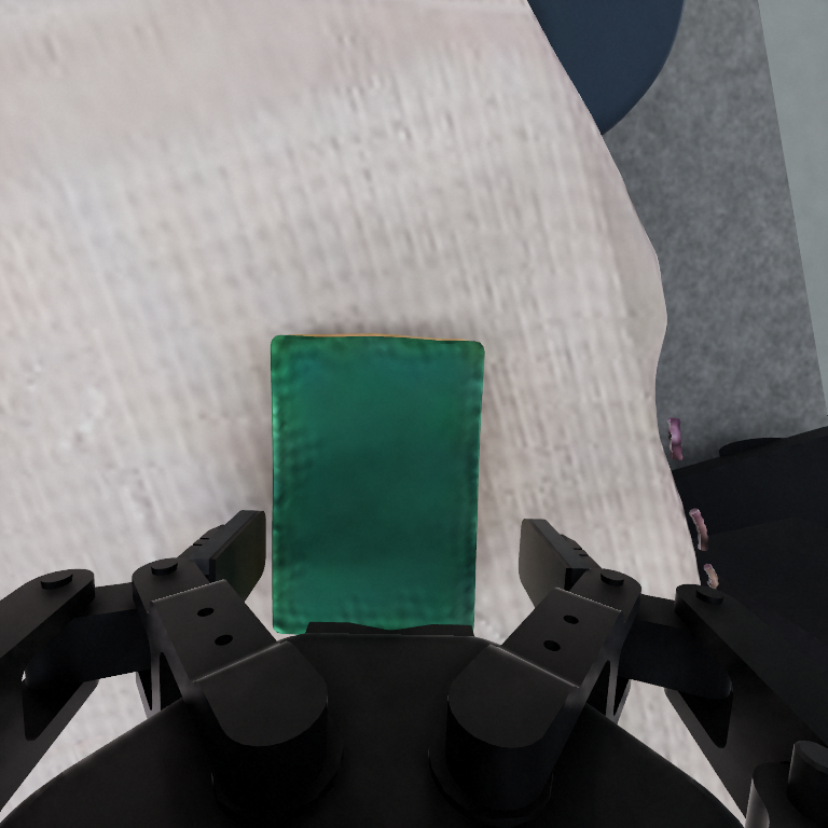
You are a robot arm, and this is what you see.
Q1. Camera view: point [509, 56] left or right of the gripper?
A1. right

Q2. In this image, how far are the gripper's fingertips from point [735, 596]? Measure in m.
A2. 0.38 m

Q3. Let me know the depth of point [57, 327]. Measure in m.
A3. 0.15 m

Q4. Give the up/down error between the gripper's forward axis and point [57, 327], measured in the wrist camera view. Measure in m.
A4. 0.07 m up

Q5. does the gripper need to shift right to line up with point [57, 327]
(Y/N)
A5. N

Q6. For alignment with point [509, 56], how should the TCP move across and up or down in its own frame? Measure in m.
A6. 0.04 m right; 0.17 m up

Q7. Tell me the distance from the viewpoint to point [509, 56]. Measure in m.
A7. 0.15 m

